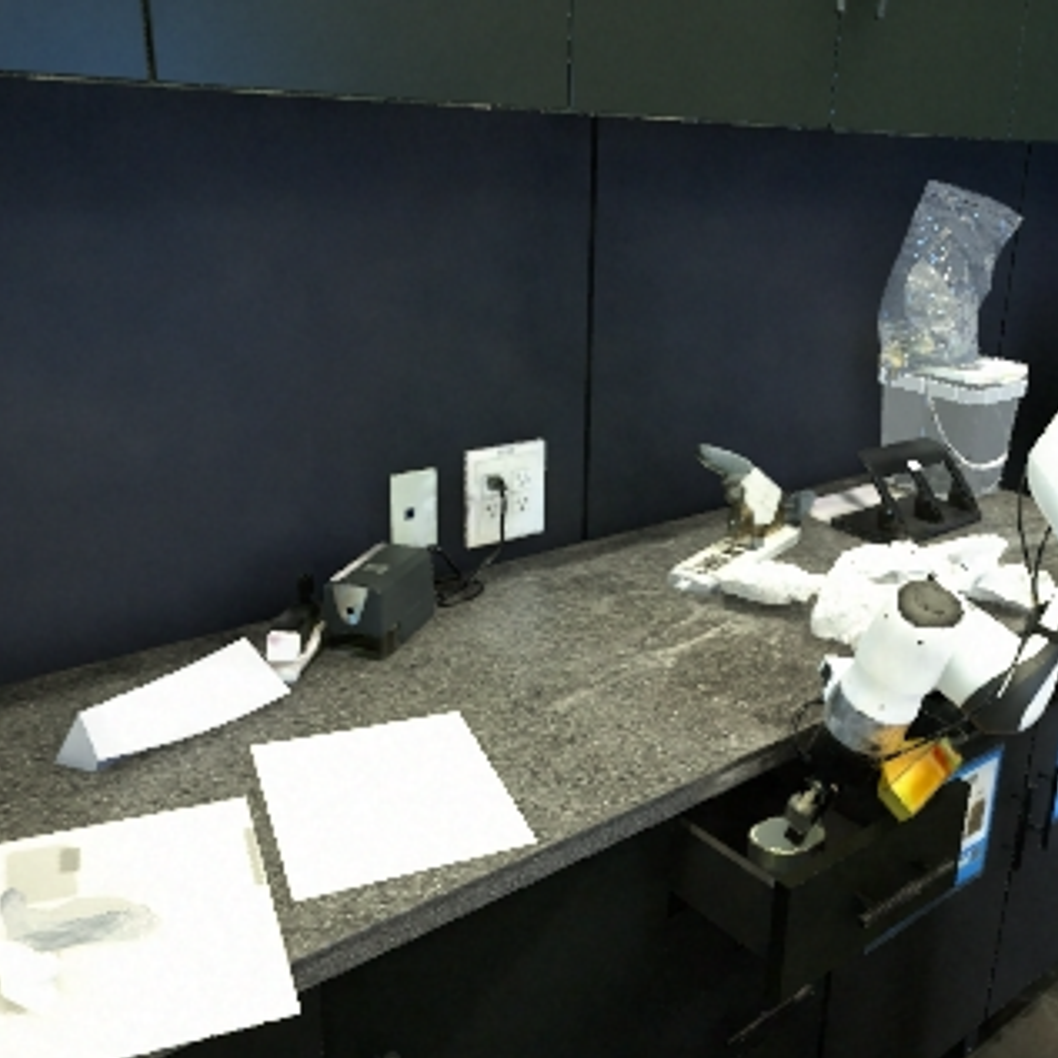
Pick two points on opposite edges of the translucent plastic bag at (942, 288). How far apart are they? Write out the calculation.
True span: about 34.1 cm
Edge pixels: (915, 369), (974, 194)
Span in the image = sqrt((974 - 915)^2 + (369 - 194)^2) = 185 px
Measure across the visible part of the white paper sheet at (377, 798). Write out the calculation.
True span: about 21.8 cm
Edge pixels: (274, 824), (493, 769)
Span in the image = sqrt((493 - 274)^2 + (824 - 769)^2) = 226 px
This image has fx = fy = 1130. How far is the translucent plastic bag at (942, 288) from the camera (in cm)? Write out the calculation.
Depth = focal length * true span / span in the image = 1130 * 34.1 / 185 = 208.3 cm
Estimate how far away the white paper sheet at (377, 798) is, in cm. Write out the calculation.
Depth = focal length * true span / span in the image = 1130 * 21.8 / 226 = 109.0 cm
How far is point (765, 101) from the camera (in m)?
1.405
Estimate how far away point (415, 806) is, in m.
1.112
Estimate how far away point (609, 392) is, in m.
1.791
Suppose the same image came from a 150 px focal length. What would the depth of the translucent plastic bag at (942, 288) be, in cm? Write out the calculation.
Depth = focal length * true span / span in the image = 150 * 34.1 / 185 = 27.6 cm
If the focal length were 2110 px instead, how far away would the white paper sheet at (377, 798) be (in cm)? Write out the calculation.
Depth = focal length * true span / span in the image = 2110 * 21.8 / 226 = 203.5 cm
